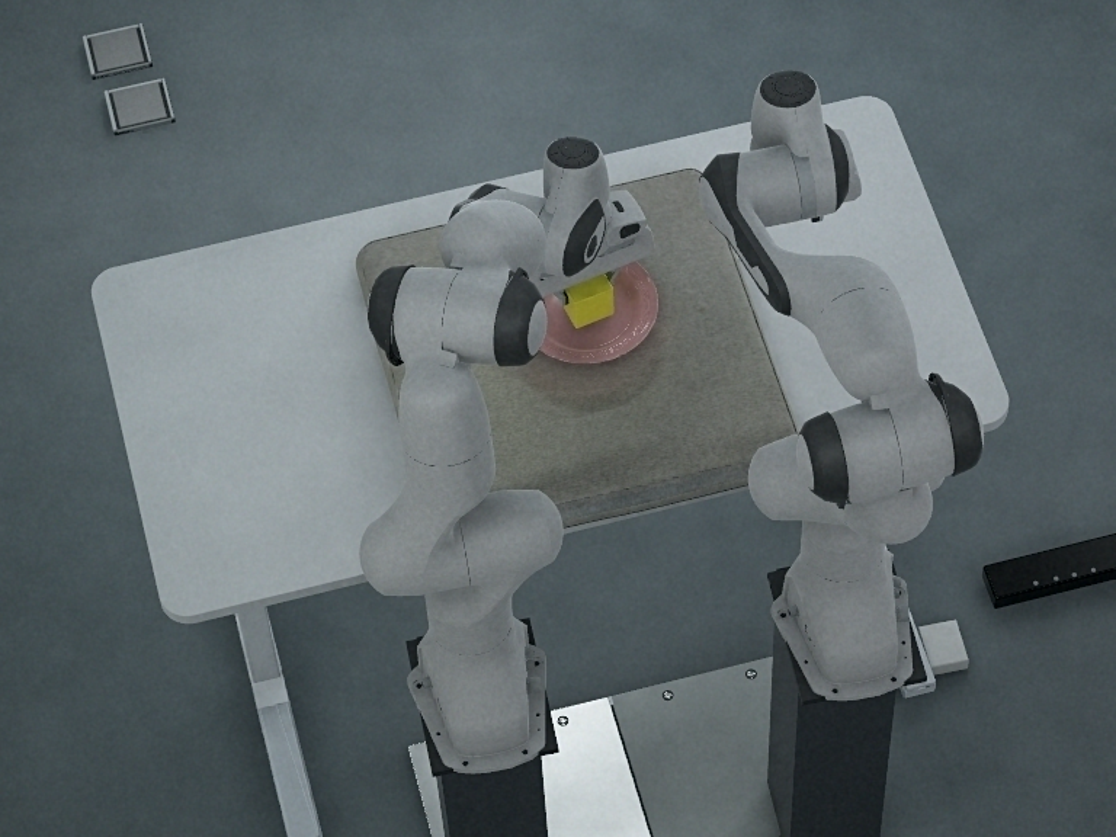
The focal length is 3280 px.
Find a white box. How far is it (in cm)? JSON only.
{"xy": [939, 651], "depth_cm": 510.5}
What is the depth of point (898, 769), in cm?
503.0
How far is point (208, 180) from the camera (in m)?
5.70
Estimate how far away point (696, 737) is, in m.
5.06
